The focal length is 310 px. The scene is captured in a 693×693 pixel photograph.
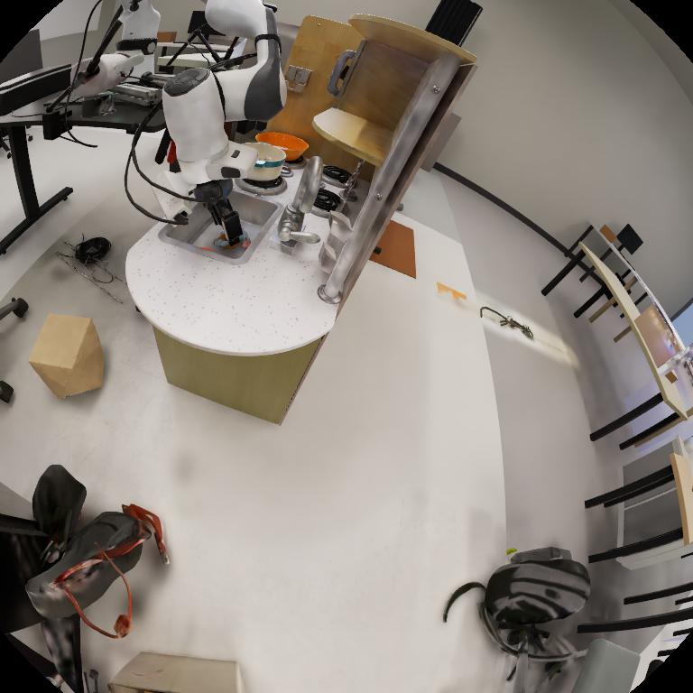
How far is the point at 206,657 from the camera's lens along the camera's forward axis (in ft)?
1.48

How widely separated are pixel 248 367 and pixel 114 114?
0.75m

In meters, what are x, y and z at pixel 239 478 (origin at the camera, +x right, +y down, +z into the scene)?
(-0.309, 0.383, 0.800)

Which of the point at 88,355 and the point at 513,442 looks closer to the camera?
the point at 88,355

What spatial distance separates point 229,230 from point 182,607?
92.1cm

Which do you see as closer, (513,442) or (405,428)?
(405,428)

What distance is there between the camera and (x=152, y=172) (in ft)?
4.80

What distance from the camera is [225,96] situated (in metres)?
0.34

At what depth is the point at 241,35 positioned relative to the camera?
0.34 meters

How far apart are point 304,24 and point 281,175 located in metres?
0.49

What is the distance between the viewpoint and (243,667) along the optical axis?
1.531ft

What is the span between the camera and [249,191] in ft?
2.07

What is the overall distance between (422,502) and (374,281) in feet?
3.44

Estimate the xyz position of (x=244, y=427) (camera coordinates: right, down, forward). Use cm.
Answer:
(-31.6, 24.9, 89.5)

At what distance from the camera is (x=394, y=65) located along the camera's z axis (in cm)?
40.5

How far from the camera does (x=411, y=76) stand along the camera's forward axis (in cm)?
41.8

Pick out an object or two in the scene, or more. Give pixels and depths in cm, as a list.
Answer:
- light brown faceted block [78, 352]: 62.9 cm
- bag [65, 496]: 41.6 cm
- rucksack [521, 595]: 64.3 cm

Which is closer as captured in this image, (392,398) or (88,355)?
(88,355)
